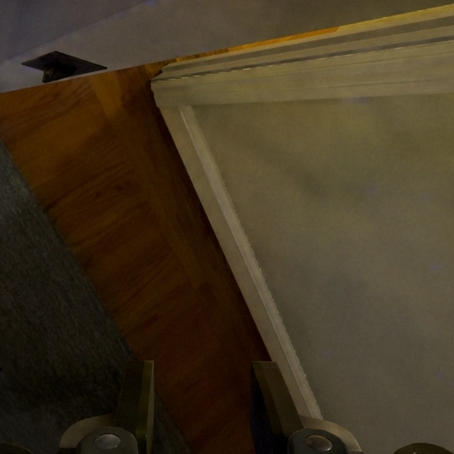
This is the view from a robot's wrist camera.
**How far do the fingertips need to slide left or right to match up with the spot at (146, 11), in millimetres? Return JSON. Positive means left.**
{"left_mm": 16}

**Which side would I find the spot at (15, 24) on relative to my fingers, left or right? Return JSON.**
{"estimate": "left"}

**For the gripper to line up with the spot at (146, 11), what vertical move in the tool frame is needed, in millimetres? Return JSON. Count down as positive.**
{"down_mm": -108}

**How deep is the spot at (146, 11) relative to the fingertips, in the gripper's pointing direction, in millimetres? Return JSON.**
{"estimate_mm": 10}

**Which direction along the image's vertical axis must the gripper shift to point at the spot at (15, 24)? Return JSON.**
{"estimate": "up"}

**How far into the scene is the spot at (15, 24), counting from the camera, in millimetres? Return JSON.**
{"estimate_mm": 261}

